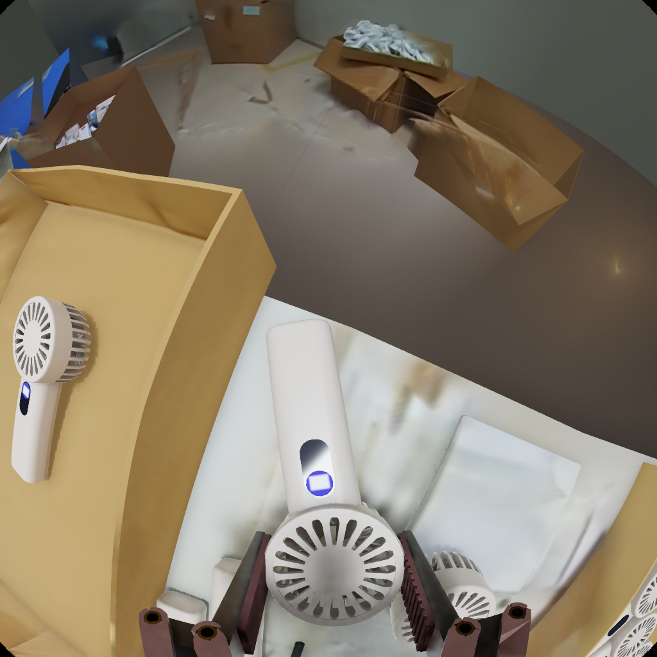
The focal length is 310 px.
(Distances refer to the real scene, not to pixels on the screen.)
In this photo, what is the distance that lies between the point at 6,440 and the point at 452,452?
14.92 inches

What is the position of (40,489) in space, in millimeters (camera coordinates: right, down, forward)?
(-243, 136, 159)

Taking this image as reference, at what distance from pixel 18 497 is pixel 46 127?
4.949 ft

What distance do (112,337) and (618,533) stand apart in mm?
443

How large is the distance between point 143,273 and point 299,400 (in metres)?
0.162

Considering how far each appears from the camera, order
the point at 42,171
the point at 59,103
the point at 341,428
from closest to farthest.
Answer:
the point at 341,428 → the point at 42,171 → the point at 59,103

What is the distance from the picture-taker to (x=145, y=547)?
119 millimetres

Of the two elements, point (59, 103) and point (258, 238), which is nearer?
point (258, 238)

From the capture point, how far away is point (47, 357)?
14.1 cm

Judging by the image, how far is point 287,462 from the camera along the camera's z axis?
126 mm

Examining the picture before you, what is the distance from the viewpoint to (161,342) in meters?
0.117

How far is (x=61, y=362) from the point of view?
0.150 meters

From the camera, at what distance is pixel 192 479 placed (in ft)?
0.559

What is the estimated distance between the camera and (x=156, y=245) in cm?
21.1

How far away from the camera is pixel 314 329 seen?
0.481 feet

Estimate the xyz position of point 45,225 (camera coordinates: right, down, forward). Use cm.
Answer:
(-30.0, -10.9, 22.2)

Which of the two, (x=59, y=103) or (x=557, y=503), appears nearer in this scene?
(x=557, y=503)
